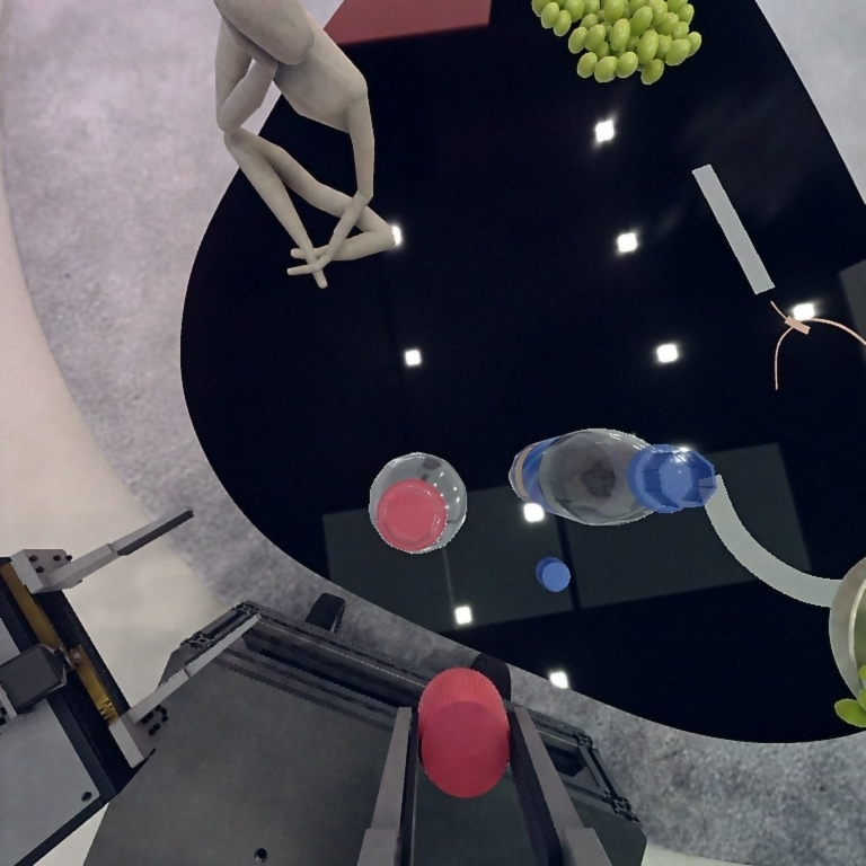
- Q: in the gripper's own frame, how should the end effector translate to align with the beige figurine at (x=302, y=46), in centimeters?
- left by 9.1cm; up by 34.9cm
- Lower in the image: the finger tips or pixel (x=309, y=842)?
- pixel (x=309, y=842)
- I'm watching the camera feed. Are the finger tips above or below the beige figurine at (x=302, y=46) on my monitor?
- below
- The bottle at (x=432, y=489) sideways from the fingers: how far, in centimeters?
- left by 1.0cm
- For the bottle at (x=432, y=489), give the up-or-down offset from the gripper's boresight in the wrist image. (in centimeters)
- up by 7.8cm
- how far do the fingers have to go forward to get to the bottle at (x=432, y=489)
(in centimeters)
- approx. 3.1cm
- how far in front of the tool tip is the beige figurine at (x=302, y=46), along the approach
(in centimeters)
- approx. 6.1cm
